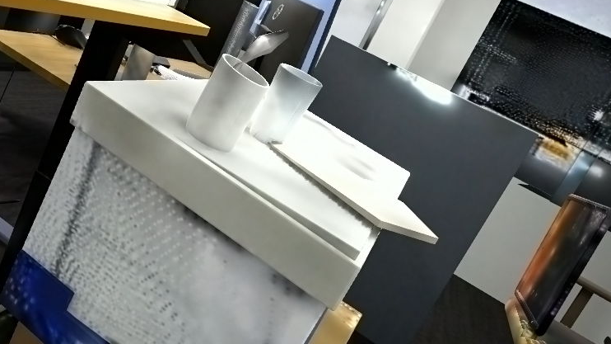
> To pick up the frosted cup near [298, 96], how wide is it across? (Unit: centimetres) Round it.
roughly 5 cm
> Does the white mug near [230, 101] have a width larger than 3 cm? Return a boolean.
True
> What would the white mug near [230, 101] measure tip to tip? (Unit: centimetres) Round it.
Estimated 10 cm.
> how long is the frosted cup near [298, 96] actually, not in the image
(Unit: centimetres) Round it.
It's about 11 cm long.
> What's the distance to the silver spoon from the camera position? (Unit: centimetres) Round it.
Approximately 57 cm.
